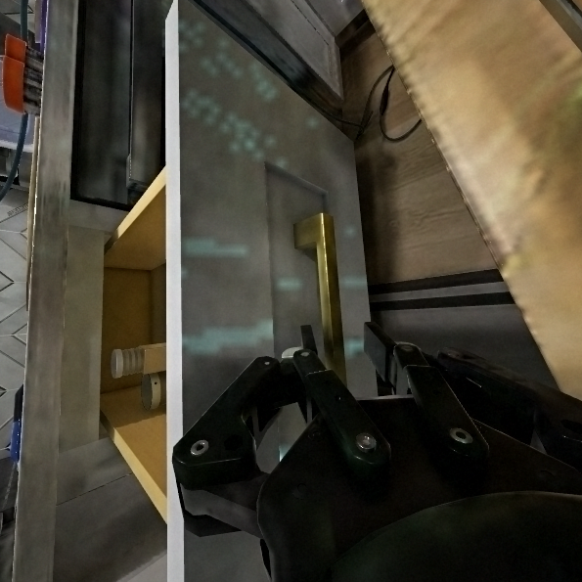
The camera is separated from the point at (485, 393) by 10.9 cm.
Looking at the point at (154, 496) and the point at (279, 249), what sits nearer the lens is the point at (279, 249).
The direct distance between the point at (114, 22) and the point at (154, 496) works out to 65.9 cm.
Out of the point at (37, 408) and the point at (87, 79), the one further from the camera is the point at (87, 79).
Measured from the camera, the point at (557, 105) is 12.8 cm away.
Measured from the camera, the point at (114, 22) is 38.8 cm away.
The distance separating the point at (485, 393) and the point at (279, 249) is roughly 13.2 cm.
